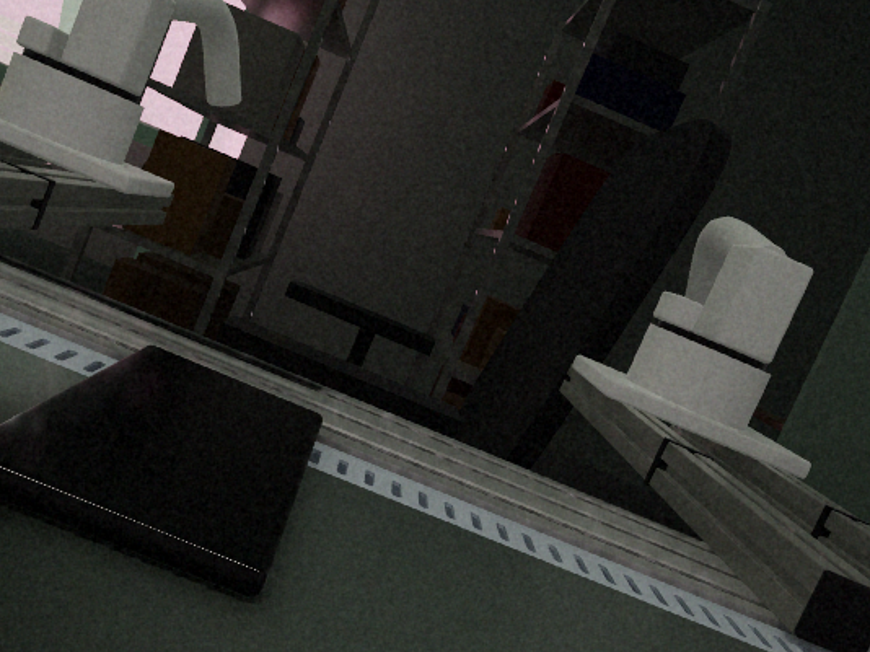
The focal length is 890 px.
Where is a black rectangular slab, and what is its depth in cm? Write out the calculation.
Pixel: (166, 457)
Edge pixels: (35, 405), (291, 507)
Size in the image = sqrt((291 - 35)**2 + (507 - 405)**2) = 276 px
True size ~ 7.4 cm
Distance = focal length * true size / size in the image = 890 * 7.4 / 276 = 23.9 cm
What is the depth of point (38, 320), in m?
0.350
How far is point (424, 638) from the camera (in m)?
0.220
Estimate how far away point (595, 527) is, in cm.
39.6
